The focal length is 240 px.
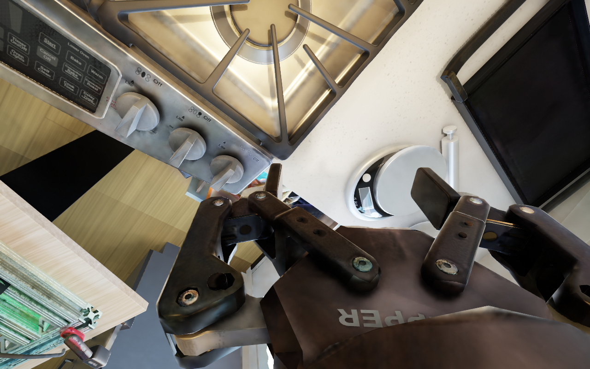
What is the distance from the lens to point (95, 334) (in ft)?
1.726

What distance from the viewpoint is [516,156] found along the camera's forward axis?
0.502 metres

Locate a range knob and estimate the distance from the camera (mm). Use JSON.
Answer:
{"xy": [191, 144], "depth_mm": 327}

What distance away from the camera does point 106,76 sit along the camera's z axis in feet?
1.005

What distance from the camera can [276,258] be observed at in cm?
10.5

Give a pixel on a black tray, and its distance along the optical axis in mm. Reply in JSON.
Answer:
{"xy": [536, 137], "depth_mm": 489}

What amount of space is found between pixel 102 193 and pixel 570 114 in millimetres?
1769

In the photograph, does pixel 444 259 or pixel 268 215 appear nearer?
pixel 444 259

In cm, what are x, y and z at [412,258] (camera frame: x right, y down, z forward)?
(4.0, 2.5, 8.2)

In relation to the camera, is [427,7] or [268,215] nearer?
[268,215]

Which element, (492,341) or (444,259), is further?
(444,259)

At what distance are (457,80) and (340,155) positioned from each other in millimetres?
218

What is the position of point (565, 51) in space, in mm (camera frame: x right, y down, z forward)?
(462, -226, 414)

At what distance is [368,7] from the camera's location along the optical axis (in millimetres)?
363

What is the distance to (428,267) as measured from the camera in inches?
2.86

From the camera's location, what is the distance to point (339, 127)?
41.9 centimetres

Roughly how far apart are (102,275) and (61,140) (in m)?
1.049

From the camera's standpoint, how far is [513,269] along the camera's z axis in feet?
0.350

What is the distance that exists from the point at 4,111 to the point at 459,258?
1.650m
